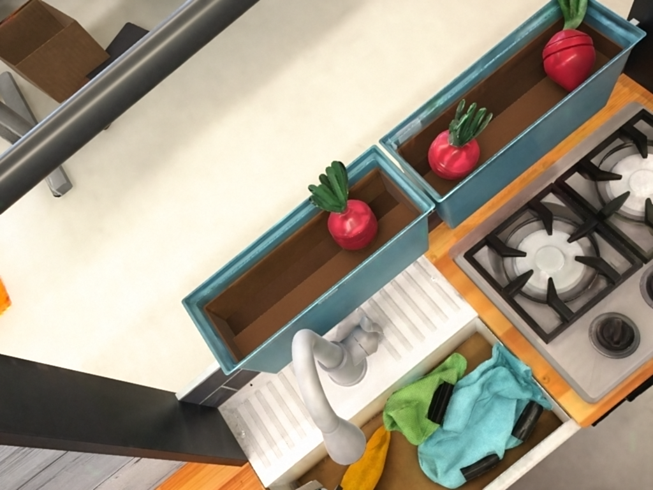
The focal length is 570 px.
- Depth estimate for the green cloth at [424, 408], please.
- ~672 millimetres
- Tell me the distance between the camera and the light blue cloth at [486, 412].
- ~686 millimetres
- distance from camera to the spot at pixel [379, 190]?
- ~644 millimetres
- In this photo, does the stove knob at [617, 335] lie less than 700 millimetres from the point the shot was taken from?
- yes
